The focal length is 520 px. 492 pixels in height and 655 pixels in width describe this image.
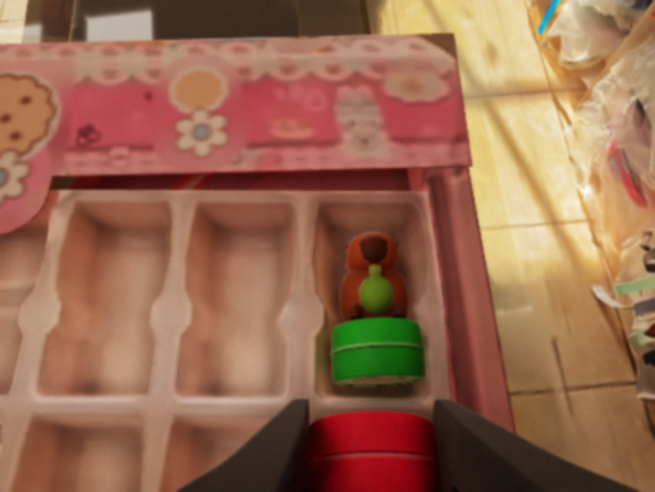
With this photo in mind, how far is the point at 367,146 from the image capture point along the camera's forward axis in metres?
0.137

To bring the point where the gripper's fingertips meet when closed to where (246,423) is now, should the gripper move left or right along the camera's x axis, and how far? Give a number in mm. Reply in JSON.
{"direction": "left", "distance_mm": 27}

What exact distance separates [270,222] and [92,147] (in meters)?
0.051

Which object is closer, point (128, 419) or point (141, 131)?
point (128, 419)

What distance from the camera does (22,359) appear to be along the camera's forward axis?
0.121m

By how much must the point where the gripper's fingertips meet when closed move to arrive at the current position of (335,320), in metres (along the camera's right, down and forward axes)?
(-0.005, -0.013, 0.045)

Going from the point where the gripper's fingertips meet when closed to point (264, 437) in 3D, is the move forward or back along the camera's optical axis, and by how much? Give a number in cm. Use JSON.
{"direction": "back", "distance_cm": 2.6}

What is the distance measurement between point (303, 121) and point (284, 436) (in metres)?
0.095

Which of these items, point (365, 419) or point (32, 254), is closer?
point (365, 419)

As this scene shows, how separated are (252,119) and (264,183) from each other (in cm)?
2.2

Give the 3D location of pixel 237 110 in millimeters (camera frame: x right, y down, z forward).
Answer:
(-25, -37, 142)

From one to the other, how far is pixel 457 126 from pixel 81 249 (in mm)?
106

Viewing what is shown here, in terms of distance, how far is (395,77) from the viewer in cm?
14.5

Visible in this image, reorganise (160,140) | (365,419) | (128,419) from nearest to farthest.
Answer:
1. (365,419)
2. (128,419)
3. (160,140)

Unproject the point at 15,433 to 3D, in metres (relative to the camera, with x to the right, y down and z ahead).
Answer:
(-0.069, 0.042, 0.115)

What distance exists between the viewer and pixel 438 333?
0.400 feet

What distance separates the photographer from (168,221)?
0.142 m

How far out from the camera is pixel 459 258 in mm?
127

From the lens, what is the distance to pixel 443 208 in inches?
5.18

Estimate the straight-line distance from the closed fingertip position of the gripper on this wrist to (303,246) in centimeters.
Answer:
5.2

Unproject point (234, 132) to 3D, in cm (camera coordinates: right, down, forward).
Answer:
(-2.5, -3.0, 13.9)

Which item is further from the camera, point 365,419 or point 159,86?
point 159,86

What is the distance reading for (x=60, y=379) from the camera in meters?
0.126

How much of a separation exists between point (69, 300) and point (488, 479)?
10.9 centimetres

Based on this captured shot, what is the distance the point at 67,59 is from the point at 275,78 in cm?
6.1

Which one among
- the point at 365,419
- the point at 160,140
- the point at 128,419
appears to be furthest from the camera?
the point at 160,140

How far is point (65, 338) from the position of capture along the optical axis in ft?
0.422
